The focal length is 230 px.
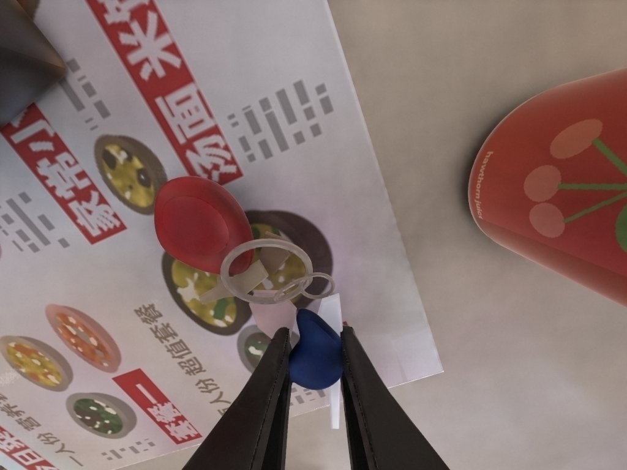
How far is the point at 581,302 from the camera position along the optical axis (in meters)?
0.117

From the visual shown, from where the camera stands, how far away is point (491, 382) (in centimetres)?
13.6

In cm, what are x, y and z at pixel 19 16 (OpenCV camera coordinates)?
(-9.3, -6.9, 7.2)

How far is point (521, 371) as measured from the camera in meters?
0.133

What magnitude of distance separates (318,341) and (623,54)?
0.495 ft

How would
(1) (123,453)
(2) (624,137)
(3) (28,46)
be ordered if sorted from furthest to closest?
1. (1) (123,453)
2. (3) (28,46)
3. (2) (624,137)

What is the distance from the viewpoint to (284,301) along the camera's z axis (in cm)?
8.9

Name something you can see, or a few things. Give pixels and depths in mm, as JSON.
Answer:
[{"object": "keychain", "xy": [206, 243], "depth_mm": 78}]

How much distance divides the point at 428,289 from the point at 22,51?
173 mm

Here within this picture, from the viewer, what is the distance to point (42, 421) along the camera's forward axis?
14.3 cm

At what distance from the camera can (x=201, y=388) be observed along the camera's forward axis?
0.134 meters

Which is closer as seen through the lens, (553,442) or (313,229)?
(313,229)

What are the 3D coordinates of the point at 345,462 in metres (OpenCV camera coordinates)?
(0.023, 0.162, 0.161)

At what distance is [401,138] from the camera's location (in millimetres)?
91

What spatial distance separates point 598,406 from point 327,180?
8.78 inches

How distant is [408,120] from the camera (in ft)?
0.290

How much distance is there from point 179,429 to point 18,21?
8.13 inches

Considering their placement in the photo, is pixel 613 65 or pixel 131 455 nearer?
pixel 613 65
